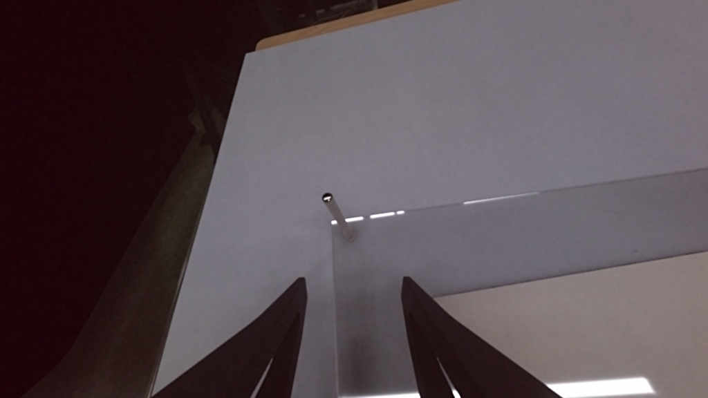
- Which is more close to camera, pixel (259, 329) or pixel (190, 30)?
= pixel (259, 329)
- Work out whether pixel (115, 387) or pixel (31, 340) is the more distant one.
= pixel (115, 387)
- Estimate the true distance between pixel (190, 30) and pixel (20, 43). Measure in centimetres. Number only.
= 58.7
